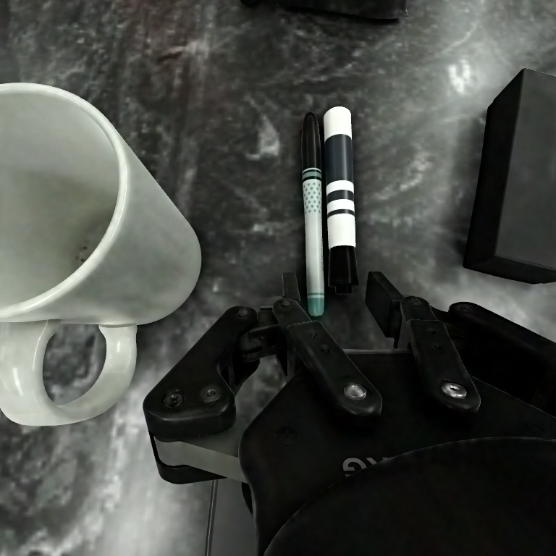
(1) I need to know which is nearer the camera, pixel <486, 434> or the white marker at pixel <313, 286>.
Solution: pixel <486, 434>
(2) Report the point-to-point distance between the white marker at pixel <313, 286> and pixel <508, 158>. I need it in m.
Solution: 0.135
(3) how far away is pixel <508, 158> from the camera in this shot
I need it in m.
Solution: 0.169
(4) In terms of distance to the camera, which is greater: pixel <296, 293> or pixel <485, 211>?
Solution: pixel <485, 211>
(5) How far away does pixel <318, 216> sit from the point where this was shot? I need it in m.
Solution: 0.181
(6) closest to cam between pixel <533, 117> and pixel <325, 435>?
Solution: pixel <325, 435>
